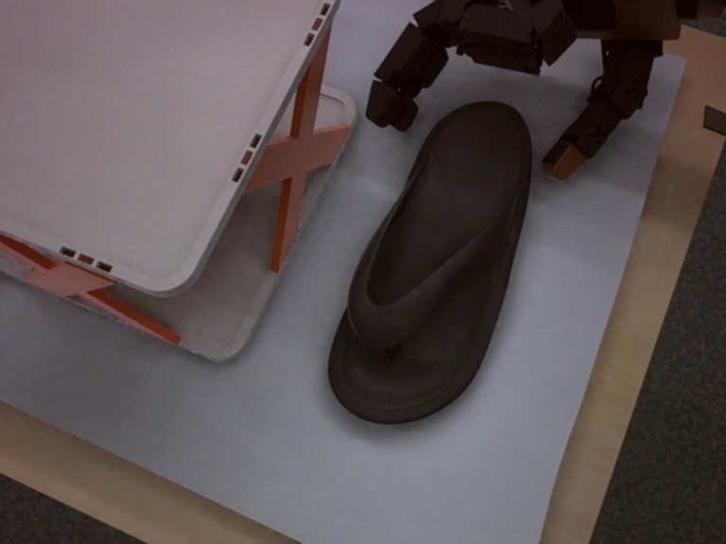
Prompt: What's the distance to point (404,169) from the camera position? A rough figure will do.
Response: 72 centimeters

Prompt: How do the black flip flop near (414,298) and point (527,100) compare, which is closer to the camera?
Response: the black flip flop near (414,298)

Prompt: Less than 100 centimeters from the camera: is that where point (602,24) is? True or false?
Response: true

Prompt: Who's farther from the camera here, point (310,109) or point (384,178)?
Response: point (384,178)

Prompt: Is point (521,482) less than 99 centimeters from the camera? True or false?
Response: true

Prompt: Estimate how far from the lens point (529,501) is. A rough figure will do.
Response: 62 centimeters

